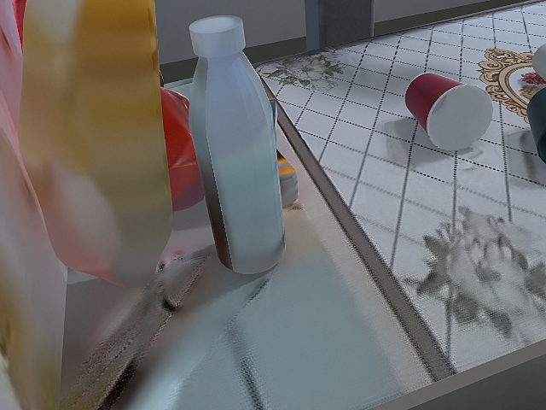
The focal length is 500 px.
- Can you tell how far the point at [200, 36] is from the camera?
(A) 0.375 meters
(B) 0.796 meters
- A
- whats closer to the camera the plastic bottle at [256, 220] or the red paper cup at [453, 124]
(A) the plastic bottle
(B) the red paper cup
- A
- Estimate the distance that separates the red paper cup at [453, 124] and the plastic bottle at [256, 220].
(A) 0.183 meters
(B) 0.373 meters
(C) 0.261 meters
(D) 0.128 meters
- B
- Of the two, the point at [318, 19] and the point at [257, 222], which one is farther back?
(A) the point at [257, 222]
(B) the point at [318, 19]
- B
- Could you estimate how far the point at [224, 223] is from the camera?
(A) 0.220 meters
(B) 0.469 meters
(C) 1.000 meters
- B
